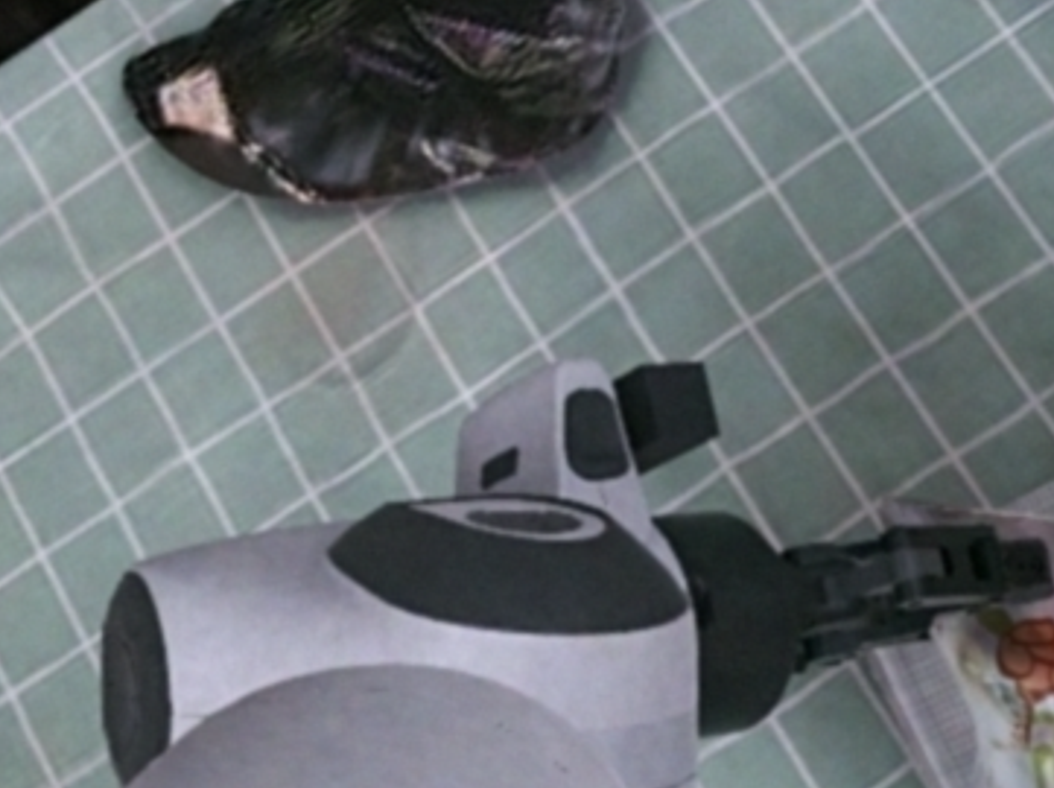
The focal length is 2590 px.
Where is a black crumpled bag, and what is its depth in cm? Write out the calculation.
Position in the image: (454, 18)
Edge pixels: (143, 126), (656, 26)
Span in the image = sqrt((656 - 143)**2 + (126 - 26)**2) = 523 px
Actual span ~ 23.1 cm
Distance from the camera = focal length * actual span / span in the image = 2590 * 23.1 / 523 = 114.4 cm
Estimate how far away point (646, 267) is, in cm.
108.3
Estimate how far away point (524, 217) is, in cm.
110.7
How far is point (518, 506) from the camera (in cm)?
72.7
